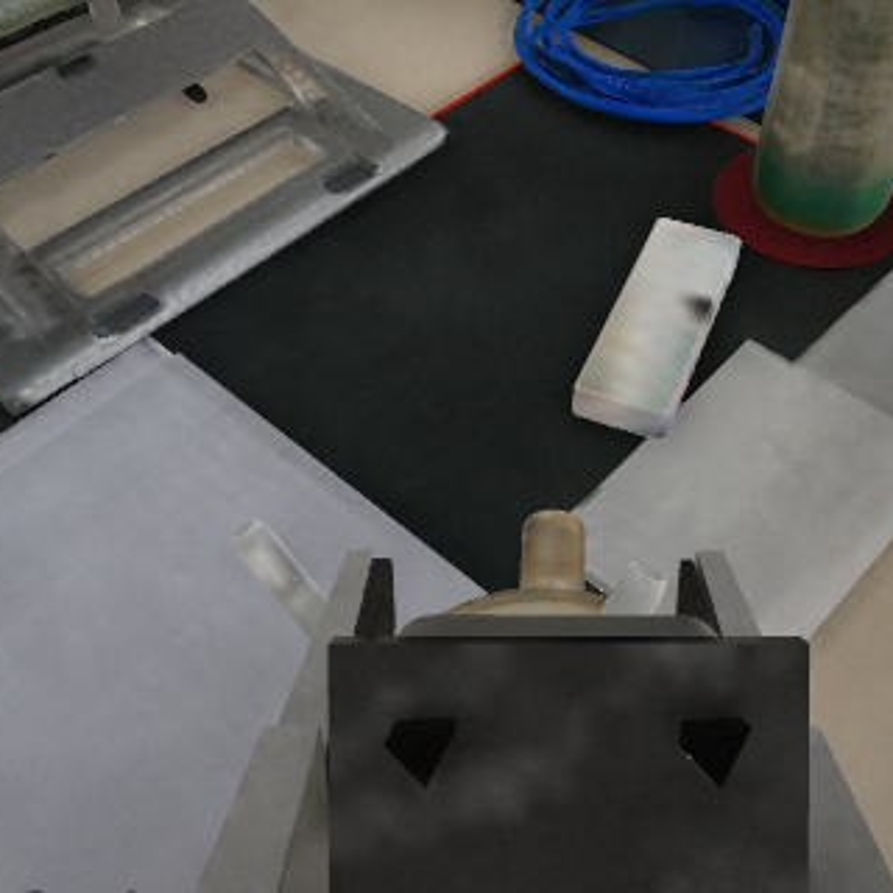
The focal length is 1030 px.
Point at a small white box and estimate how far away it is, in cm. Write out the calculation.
Position in the image: (662, 294)
Edges: (614, 308), (702, 345)
Span in pixels = √((702 - 614)² + (345 - 308)²) = 95 px
True span ≈ 3.7 cm
Depth = focal length × true span / span in pixels = 1030 × 3.7 / 95 = 40.1 cm
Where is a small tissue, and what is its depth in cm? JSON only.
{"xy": [886, 339], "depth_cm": 40.3}
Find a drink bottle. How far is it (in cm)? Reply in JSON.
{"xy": [872, 87], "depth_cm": 37.9}
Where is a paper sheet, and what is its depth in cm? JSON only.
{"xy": [87, 394], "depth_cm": 38.4}
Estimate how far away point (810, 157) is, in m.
0.41
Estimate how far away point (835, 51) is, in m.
0.37
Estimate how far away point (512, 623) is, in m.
0.07
